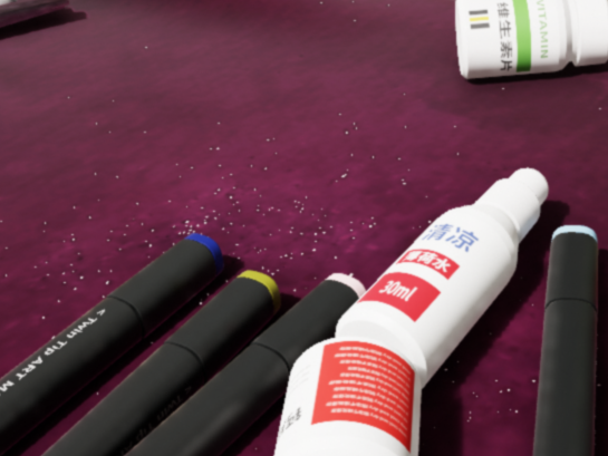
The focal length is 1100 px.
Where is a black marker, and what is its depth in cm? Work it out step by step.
Pixel: (117, 317)
Endpoints: (73, 322), (109, 365)
Apparent size = sqrt((109 - 73)^2 + (365 - 322)^2) = 56 px
Real size ≈ 1.6 cm
Depth = focal length * real size / apparent size = 1100 * 1.6 / 56 = 31.4 cm
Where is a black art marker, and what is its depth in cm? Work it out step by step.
Pixel: (570, 449)
Endpoints: (540, 366), (595, 371)
Apparent size = sqrt((595 - 540)^2 + (371 - 366)^2) = 55 px
Real size ≈ 1.4 cm
Depth = focal length * real size / apparent size = 1100 * 1.4 / 55 = 28.0 cm
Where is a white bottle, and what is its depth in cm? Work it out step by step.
Pixel: (462, 242)
Endpoints: (399, 257), (477, 320)
Apparent size = sqrt((477 - 399)^2 + (320 - 257)^2) = 100 px
Real size ≈ 2.8 cm
Depth = focal length * real size / apparent size = 1100 * 2.8 / 100 = 30.8 cm
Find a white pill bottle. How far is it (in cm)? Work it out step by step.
Pixel: (534, 16)
Endpoints: (456, 37), (577, 27)
Apparent size = sqrt((577 - 456)^2 + (37 - 27)^2) = 121 px
Real size ≈ 5.1 cm
Depth = focal length * real size / apparent size = 1100 * 5.1 / 121 = 46.4 cm
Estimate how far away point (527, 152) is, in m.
0.402
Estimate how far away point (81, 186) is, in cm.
40.2
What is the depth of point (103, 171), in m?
0.411
